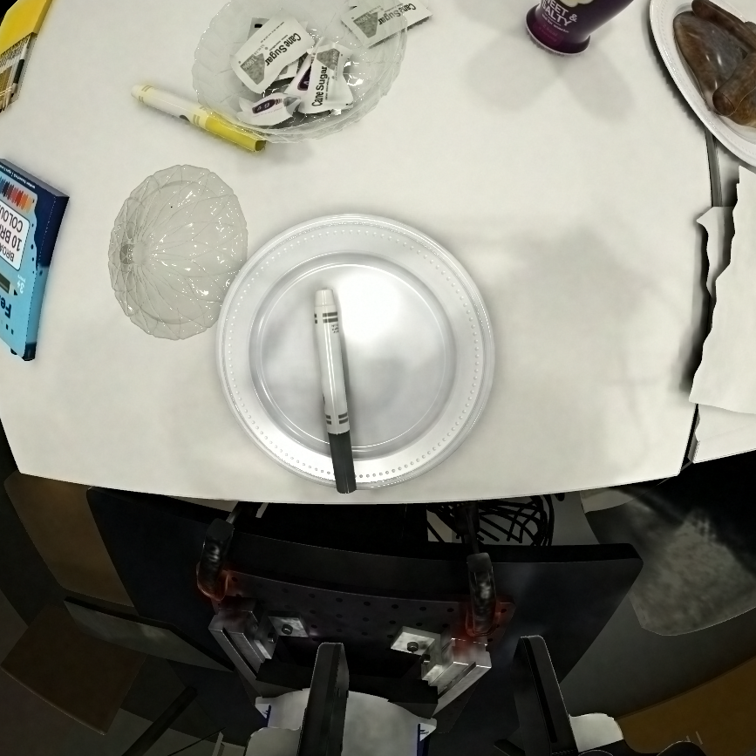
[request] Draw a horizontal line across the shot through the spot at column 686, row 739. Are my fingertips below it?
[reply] No.
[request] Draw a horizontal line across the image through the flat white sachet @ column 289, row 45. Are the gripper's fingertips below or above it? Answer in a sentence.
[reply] In the image, the gripper's fingertips are below the flat white sachet @ column 289, row 45.
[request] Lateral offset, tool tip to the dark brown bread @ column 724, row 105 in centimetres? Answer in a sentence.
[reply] To line the gripper up with the dark brown bread @ column 724, row 105, it needs to move 23.2 centimetres right.
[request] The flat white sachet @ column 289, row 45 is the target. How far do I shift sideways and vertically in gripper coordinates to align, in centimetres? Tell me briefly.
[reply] Move 8.2 centimetres left and 25.9 centimetres up.
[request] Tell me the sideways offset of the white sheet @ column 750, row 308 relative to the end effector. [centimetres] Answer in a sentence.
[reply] For the fingers to line up with the white sheet @ column 750, row 308, the hand should shift 28.4 centimetres right.
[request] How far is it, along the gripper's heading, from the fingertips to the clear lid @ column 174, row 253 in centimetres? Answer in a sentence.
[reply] The remaining forward travel before the fingers are even with the clear lid @ column 174, row 253 is 15.3 centimetres.
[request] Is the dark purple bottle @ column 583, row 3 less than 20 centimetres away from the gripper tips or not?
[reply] No.
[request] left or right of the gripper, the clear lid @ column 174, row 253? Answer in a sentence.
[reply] For alignment with the clear lid @ column 174, row 253, the direction of travel is left.
